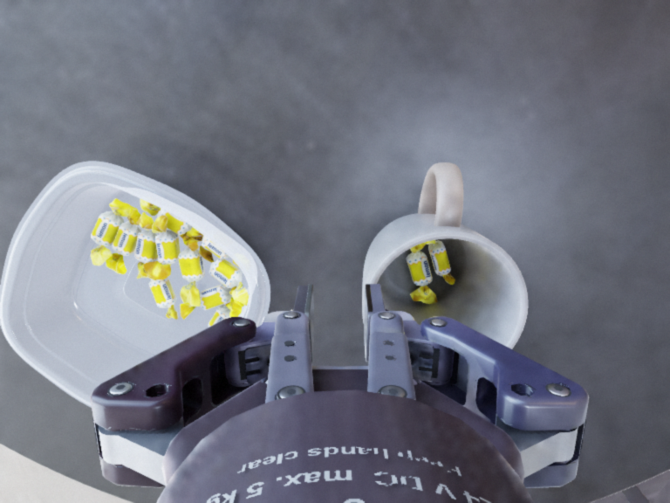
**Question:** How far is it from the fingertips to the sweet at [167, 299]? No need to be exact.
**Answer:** 18 cm.

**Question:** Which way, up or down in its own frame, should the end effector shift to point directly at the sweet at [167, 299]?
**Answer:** Down.

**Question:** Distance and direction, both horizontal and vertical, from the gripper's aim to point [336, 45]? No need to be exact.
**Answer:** Left: 0 cm; up: 14 cm.

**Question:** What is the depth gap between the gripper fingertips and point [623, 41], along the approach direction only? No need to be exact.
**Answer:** 13 cm.

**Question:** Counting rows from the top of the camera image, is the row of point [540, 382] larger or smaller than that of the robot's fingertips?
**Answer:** Larger.

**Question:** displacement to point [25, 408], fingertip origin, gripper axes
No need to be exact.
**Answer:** Left: 27 cm; down: 15 cm; forward: 14 cm.

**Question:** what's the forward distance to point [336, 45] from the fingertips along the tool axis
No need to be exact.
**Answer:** 14 cm.

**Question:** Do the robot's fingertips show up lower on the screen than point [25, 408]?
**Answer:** No.

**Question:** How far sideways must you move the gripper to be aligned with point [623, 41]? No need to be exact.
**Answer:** Right: 20 cm.

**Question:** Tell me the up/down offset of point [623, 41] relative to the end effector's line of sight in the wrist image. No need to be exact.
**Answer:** Up: 14 cm.

